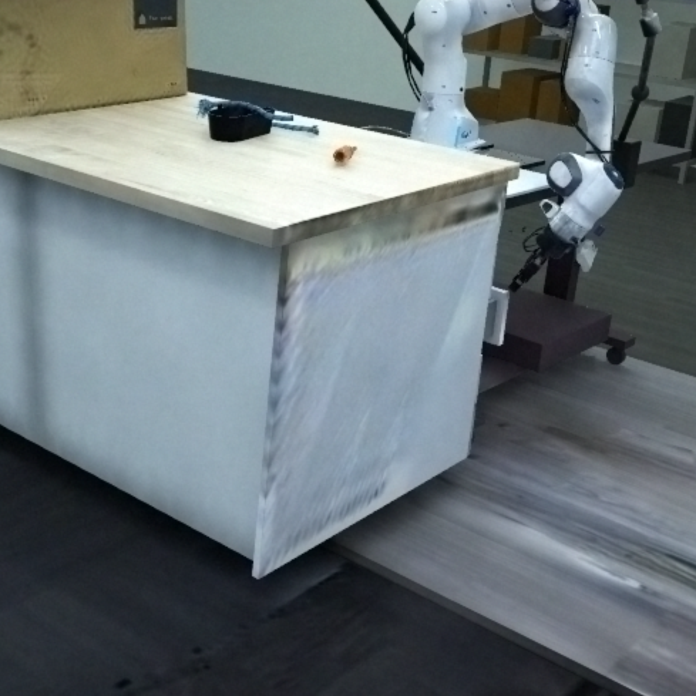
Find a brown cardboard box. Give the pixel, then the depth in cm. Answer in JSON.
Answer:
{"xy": [73, 59], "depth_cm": 271.9}

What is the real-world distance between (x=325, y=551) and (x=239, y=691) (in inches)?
20.79

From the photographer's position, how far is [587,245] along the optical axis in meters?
2.671

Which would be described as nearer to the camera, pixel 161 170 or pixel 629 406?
pixel 161 170

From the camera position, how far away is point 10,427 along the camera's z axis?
2.757 metres

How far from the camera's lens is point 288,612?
2331mm

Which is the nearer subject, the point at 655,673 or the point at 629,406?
the point at 655,673

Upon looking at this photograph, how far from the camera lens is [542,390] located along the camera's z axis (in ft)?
11.516

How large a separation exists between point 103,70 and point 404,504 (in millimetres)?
1320

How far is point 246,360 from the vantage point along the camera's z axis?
2.156 metres

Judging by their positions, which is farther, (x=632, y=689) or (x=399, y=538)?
(x=399, y=538)

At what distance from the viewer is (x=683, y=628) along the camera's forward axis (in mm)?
2390

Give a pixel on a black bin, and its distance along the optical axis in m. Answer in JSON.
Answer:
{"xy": [225, 118], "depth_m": 2.509}

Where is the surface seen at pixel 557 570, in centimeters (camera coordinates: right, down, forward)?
(47.6, 50.6, 256.3)

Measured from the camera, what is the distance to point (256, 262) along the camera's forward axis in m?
2.071

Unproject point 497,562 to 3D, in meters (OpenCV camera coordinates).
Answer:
(0.342, 0.492, 2.572)

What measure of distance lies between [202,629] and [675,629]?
993 mm

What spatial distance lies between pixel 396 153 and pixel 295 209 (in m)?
0.573

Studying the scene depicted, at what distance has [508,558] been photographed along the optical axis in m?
2.593
